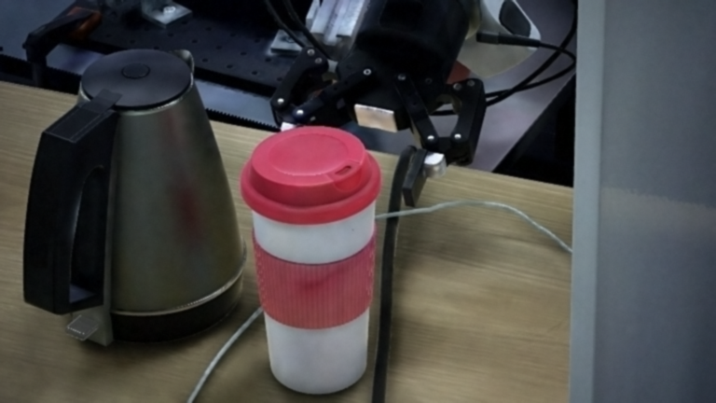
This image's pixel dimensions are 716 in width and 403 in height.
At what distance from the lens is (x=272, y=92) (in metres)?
2.215

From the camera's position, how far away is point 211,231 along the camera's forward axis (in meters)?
1.787

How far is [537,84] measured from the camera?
1.865 meters

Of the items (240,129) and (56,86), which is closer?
(240,129)

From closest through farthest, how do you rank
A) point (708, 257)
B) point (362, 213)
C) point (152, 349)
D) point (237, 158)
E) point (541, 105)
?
1. point (708, 257)
2. point (362, 213)
3. point (152, 349)
4. point (237, 158)
5. point (541, 105)

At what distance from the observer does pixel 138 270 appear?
5.821ft

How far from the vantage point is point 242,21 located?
2307mm

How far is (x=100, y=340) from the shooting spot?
71.02 inches

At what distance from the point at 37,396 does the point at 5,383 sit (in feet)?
0.096

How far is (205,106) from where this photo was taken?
2.208 metres

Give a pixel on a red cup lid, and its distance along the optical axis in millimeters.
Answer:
(298, 166), 1686 millimeters

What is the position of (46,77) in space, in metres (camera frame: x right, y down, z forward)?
(-0.281, -0.111, 2.257)

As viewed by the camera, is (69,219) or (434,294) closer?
(69,219)

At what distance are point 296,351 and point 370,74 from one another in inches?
8.17

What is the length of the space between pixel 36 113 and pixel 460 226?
15.17 inches

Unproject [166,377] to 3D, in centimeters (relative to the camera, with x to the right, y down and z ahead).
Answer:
(-13.6, 12.5, 178.0)

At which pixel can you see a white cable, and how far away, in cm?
(416, 210), 190.5 cm

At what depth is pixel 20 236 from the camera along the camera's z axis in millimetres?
1927

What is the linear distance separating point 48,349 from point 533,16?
0.711 meters
